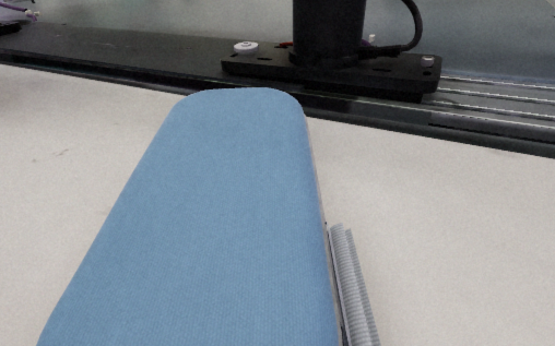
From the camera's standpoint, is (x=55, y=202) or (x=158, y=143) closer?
(x=158, y=143)

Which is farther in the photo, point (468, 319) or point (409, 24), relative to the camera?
point (409, 24)

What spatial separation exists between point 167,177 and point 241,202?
3.3 cm

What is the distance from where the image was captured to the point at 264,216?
9.7 centimetres

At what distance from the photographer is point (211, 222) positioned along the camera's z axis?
0.313 feet

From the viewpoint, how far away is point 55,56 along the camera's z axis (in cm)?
39.5

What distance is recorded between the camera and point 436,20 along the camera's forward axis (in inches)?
18.23

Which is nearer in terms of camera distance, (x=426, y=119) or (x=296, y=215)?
(x=296, y=215)

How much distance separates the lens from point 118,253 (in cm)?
8.8

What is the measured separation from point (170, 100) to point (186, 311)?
23.7 cm

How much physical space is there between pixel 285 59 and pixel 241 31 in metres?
0.200

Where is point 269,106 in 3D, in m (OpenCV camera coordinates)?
(-0.004, -0.034, 0.161)

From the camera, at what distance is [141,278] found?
81 mm

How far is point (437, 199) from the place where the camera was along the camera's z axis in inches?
6.33

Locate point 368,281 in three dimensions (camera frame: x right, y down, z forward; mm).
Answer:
(37, 44, 124)

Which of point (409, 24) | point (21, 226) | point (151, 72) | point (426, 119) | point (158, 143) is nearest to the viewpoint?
point (158, 143)

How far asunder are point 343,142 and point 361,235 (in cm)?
8.3

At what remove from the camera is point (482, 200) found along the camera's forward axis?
6.24 inches

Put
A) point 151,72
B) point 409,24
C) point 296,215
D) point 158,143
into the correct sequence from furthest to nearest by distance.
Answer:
point 409,24, point 151,72, point 158,143, point 296,215

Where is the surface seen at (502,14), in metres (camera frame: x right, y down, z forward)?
(0.342, -0.241, 0.473)

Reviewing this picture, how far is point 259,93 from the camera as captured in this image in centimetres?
17.6

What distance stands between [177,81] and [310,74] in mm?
145

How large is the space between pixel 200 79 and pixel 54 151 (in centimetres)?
15.0
